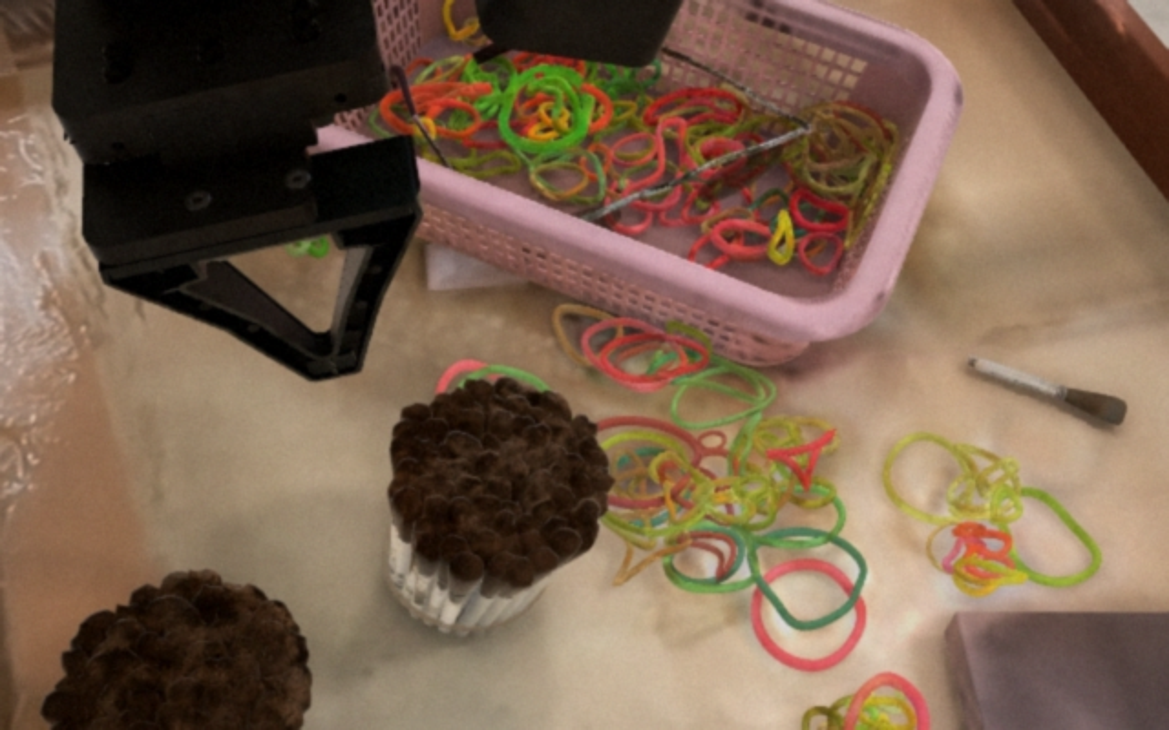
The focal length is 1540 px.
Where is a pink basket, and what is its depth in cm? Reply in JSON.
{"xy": [746, 322], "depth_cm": 48.1}
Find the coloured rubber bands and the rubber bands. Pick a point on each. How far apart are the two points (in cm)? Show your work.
Coloured rubber bands: at (634, 513), depth ≈ 48.4 cm
Rubber bands: at (972, 553), depth ≈ 49.0 cm
Offset across the image ≈ 10.9 cm
Depth offset = 49.0 - 48.4 = 0.6 cm
Straight-line distance = sqrt(offset across the image^2 + depth offset^2) = sqrt(10.9^2 + 0.6^2) = 10.9 cm
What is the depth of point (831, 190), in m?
0.59
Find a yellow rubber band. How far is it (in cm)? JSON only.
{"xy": [930, 519], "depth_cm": 50.4}
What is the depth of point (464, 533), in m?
0.42
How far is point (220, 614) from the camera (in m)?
0.39
